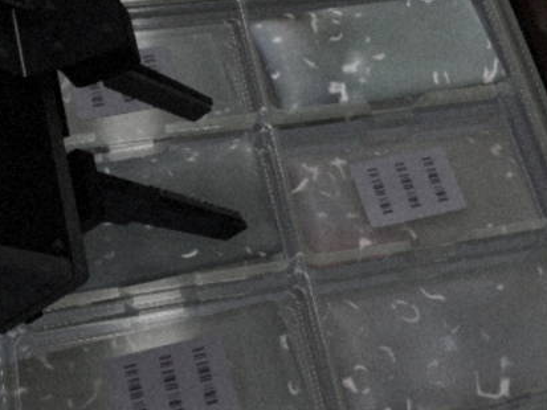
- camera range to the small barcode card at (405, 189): 17.8 in
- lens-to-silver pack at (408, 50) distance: 18.7 in
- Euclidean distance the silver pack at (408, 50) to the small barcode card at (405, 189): 3.1 in
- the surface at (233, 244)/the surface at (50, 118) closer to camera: the surface at (50, 118)
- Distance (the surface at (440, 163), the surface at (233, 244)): 4.7 in
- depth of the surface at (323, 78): 18.2 in
